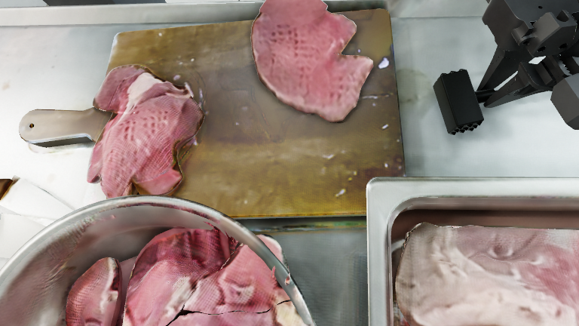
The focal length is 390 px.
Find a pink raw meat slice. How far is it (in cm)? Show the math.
Position in the image: (308, 30)
Opposite edges: (251, 30), (365, 79)
Size in the image = sqrt((365 - 251)**2 + (79 - 30)**2) = 124 px
Real size ~ 14.9 cm
Depth = focal length * real size / size in the image = 390 * 14.9 / 124 = 46.9 cm
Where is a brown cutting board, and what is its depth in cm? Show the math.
Position in the image: (273, 139)
Opposite edges: (246, 20), (264, 218)
Size in the image = sqrt((264 - 246)**2 + (218 - 20)**2) = 199 px
Real size ~ 24.2 cm
Depth = focal length * real size / size in the image = 390 * 24.2 / 199 = 47.4 cm
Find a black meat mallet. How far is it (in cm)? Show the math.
Position in the image: (448, 96)
Opposite edges: (459, 69), (477, 126)
Size in the image = sqrt((477 - 459)**2 + (126 - 69)**2) = 60 px
Real size ~ 6.4 cm
Depth = focal length * real size / size in the image = 390 * 6.4 / 60 = 41.6 cm
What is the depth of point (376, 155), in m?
0.427
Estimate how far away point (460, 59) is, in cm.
46.5
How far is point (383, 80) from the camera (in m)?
0.444
